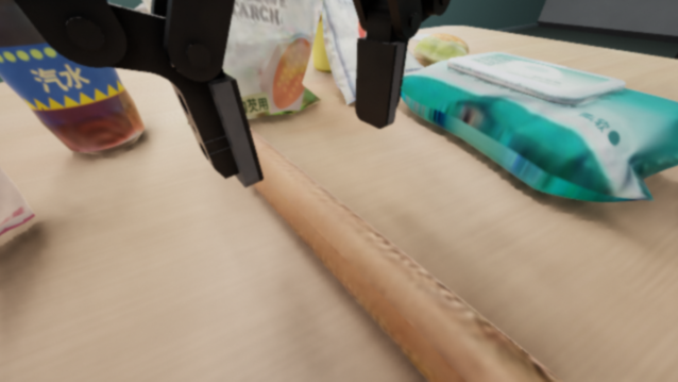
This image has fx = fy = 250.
The distance separating pixel column 536, row 351 and the wooden rolling pin at column 384, row 281 is roughly 66 mm.
Looking at the wooden rolling pin at column 384, row 281 and the teal wet wipes pack at column 565, row 125, what sits nearer the lens is the wooden rolling pin.
Seen from the camera, of pixel column 536, row 351 and pixel column 639, row 153 the further one is pixel column 639, row 153.
The picture puts pixel column 388, row 50 at a depth of 103 mm.
The camera sees pixel column 541, row 181 at a depth of 148 mm.
Looking through the camera, pixel column 444, row 179 is about 177 mm away.
